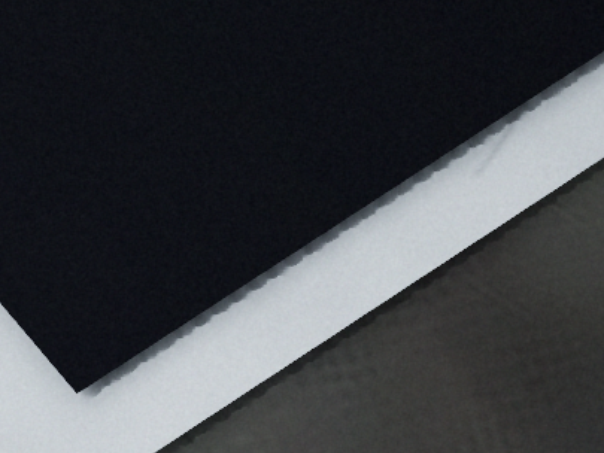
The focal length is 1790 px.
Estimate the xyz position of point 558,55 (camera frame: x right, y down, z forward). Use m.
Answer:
(0.032, -0.021, 0.221)

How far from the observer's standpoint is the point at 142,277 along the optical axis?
0.19 metres

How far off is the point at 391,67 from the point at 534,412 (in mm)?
46

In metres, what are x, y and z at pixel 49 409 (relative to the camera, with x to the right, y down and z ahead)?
(-0.026, 0.019, 0.186)

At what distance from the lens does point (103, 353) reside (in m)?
0.19

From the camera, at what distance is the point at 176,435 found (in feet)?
0.61

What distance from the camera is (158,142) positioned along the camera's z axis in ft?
0.67

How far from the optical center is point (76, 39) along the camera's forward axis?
0.692 ft

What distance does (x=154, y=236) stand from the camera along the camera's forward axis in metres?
0.20

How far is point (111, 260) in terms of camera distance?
19.5cm

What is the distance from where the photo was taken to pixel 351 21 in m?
0.22

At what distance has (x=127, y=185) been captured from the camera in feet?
0.66

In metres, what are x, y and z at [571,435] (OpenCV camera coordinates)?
(0.030, 0.023, 0.197)

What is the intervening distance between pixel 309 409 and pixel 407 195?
3.0cm
